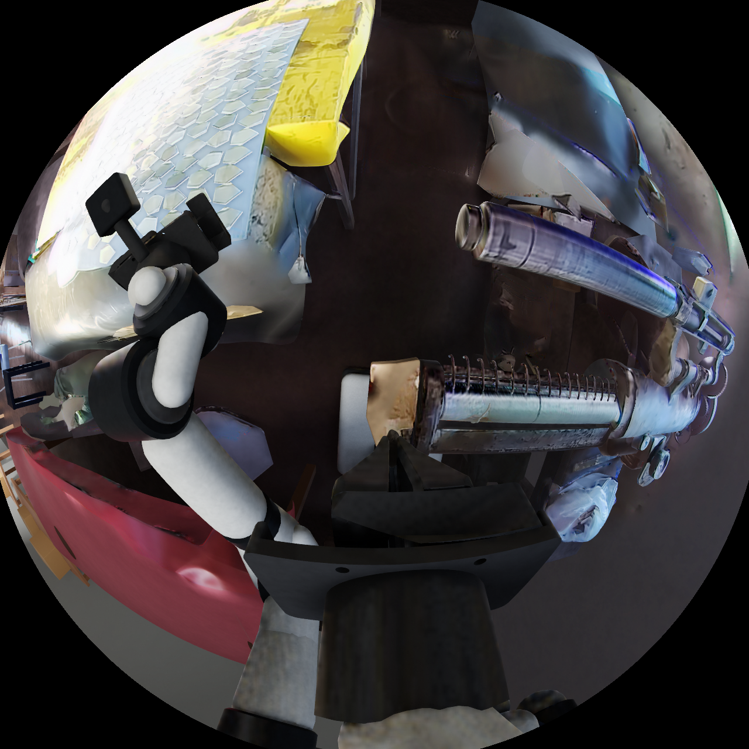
From the tips of the fingers, how far is it to the long cylinder seen at (518, 229)?
(1) 8.9 cm
(2) 15.6 cm
Answer:
(2)
